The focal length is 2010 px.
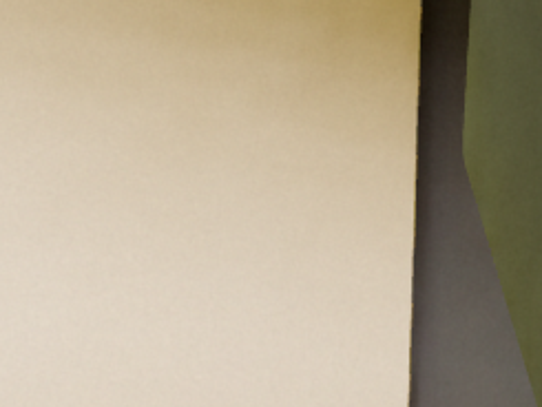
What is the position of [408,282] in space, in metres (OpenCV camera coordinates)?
(0.010, 0.006, 0.154)

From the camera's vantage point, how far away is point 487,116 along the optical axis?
82 mm

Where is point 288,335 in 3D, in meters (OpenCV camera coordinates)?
(0.001, 0.010, 0.161)

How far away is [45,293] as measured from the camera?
167 mm

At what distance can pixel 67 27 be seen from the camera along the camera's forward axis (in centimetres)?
15.3

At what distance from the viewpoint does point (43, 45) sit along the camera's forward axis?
0.506 ft

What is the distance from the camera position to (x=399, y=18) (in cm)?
14.3

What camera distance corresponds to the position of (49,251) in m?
0.16

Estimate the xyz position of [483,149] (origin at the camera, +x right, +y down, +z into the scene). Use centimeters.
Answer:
(0.9, -0.2, 8.3)

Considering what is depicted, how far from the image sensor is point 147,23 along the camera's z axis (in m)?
0.15

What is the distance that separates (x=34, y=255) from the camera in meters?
0.17

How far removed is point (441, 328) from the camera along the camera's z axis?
0.16 m
